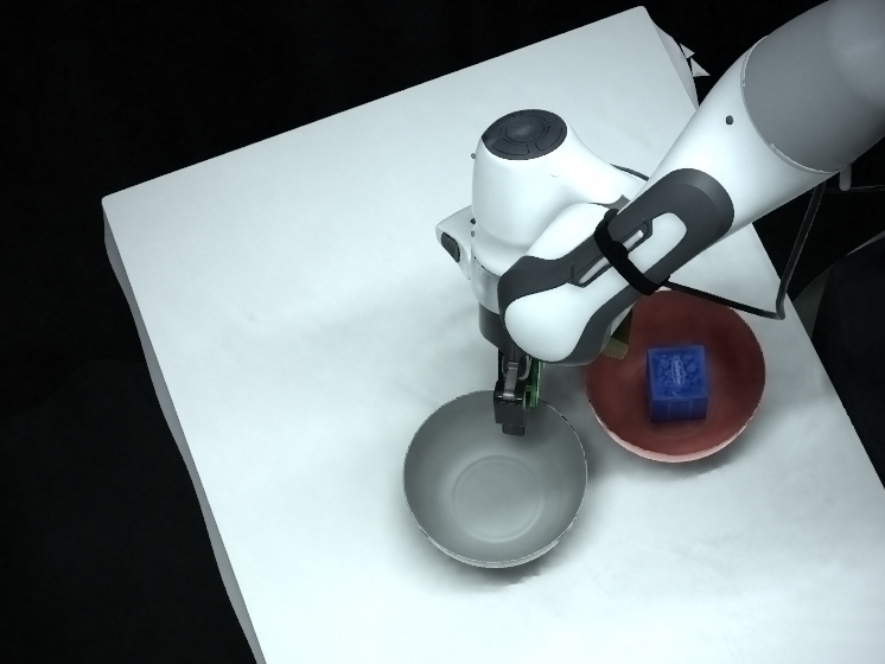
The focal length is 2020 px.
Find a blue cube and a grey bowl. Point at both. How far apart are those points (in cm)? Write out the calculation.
Blue cube: pixel (675, 383), depth ≈ 190.2 cm
Grey bowl: pixel (532, 497), depth ≈ 192.2 cm
Difference in the image plane ≈ 17.3 cm
Depth difference = 192.2 - 190.2 = 2.0 cm
Total distance = sqrt(difference in the image plane^2 + depth difference^2) = sqrt(17.3^2 + 2.0^2) = 17.4 cm
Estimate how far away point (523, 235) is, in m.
1.675
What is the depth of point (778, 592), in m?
1.882
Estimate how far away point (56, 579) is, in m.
2.703
